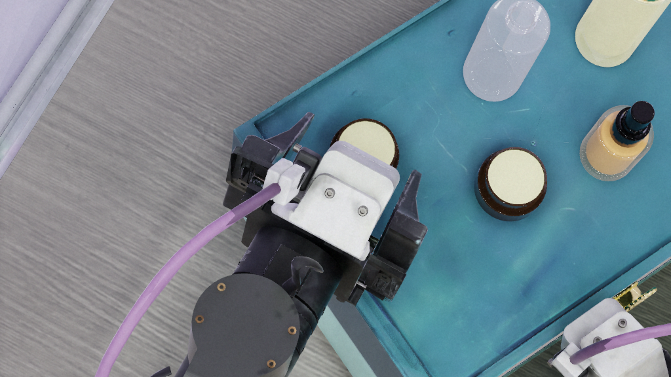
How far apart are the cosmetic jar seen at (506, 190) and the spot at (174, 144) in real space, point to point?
Somewhere around 11.8 inches.
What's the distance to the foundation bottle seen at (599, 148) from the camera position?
It's 41.4 inches away.
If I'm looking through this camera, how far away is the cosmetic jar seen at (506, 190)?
Approximately 41.6 inches.
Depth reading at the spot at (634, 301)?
I'd estimate 43.2 inches.
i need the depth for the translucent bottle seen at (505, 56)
Roughly 40.1 inches.
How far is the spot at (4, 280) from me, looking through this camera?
Roughly 47.4 inches.
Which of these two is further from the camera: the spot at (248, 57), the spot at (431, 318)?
I'd go with the spot at (248, 57).
